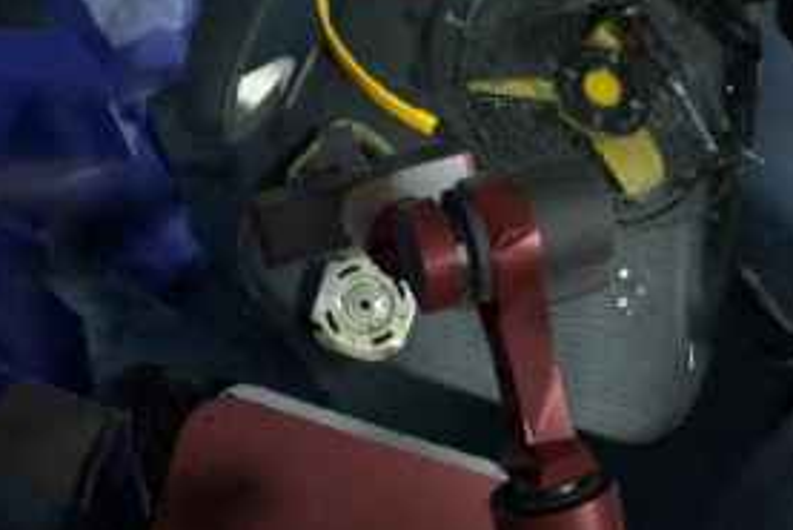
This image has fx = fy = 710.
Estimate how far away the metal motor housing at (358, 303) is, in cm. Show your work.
True span ~ 8.8 cm
Opposite edges: (318, 290), (412, 321)
Span in pixels = sqrt((412 - 318)**2 + (321 - 290)**2) = 99 px
Depth = focal length * true span / span in pixels = 710 * 8.8 / 99 = 63.1 cm
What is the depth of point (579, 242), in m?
0.335
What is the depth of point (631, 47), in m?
0.665
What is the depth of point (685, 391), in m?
0.667
